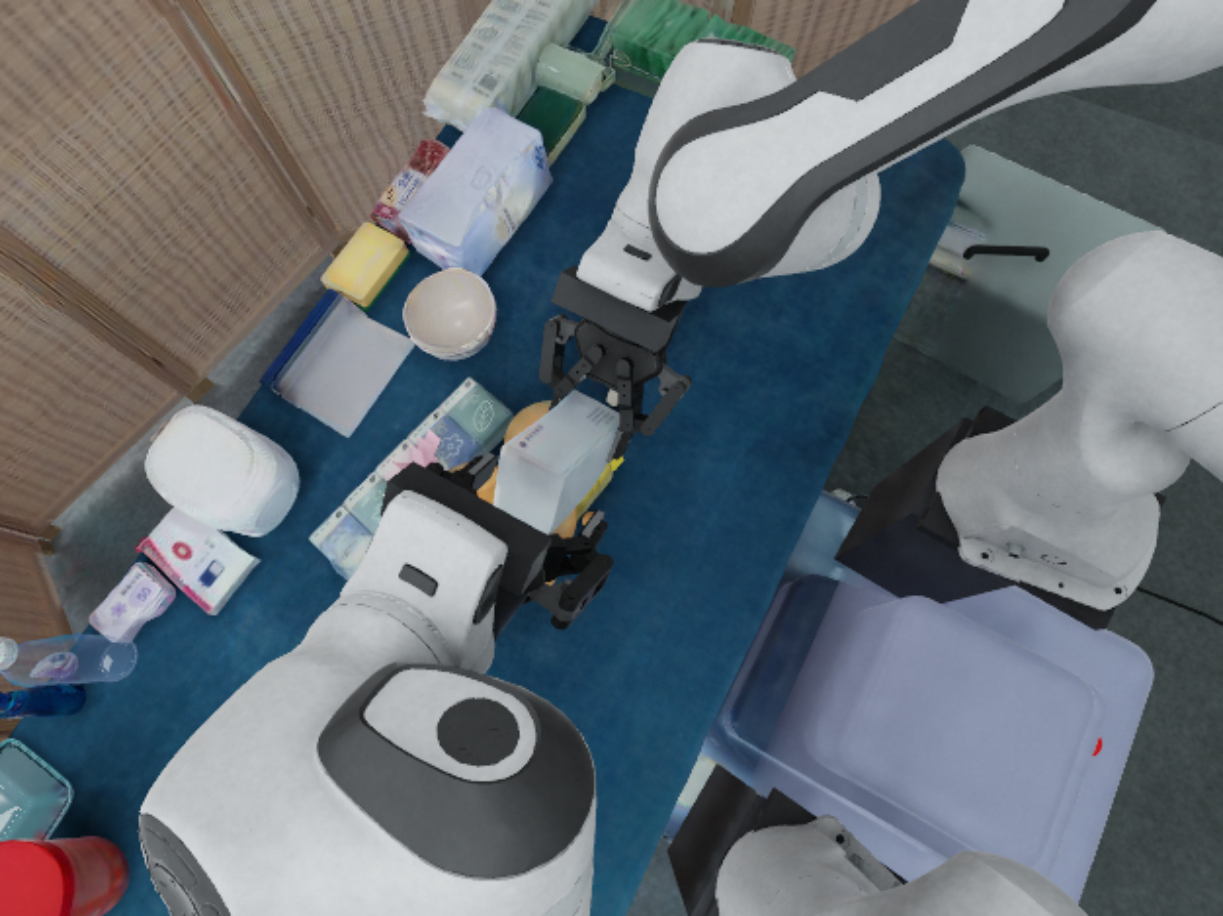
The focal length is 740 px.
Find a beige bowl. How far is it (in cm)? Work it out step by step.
Position in the image: (436, 325)
Opposite edges: (408, 332), (492, 291)
Size in the image = sqrt((492 - 408)^2 + (332 - 291)^2) = 93 px
True size: about 11.8 cm
Depth = focal length * true size / size in the image = 740 * 11.8 / 93 = 93.9 cm
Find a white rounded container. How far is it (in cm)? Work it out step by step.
Position in the image: (200, 477)
Opposite edges: (153, 435), (289, 510)
Size in the image = sqrt((289 - 153)^2 + (510 - 435)^2) = 155 px
True size: about 17.5 cm
Depth = focal length * true size / size in the image = 740 * 17.5 / 155 = 83.5 cm
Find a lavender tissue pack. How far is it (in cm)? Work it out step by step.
Position in the image: (516, 172)
Opposite edges: (428, 259), (533, 128)
Size in the image = sqrt((533 - 428)^2 + (259 - 128)^2) = 168 px
True size: about 22.3 cm
Depth = focal length * true size / size in the image = 740 * 22.3 / 168 = 98.2 cm
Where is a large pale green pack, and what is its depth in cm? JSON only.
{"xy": [489, 69], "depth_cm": 103.8}
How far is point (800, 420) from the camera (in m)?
0.903
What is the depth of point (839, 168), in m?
0.381
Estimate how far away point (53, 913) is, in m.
0.698
